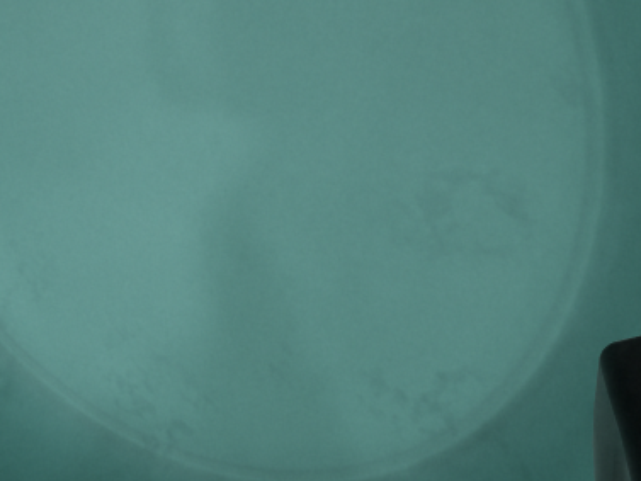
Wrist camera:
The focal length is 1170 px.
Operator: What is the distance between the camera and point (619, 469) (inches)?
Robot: 3.8 inches
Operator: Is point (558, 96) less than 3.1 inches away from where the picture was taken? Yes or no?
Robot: No
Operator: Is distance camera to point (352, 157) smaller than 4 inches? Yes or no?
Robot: No
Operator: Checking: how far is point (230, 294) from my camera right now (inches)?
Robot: 9.1 inches
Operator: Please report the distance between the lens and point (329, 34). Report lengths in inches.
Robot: 7.8 inches
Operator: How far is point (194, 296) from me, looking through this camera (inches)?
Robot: 9.3 inches
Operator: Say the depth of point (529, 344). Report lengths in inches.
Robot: 8.0 inches
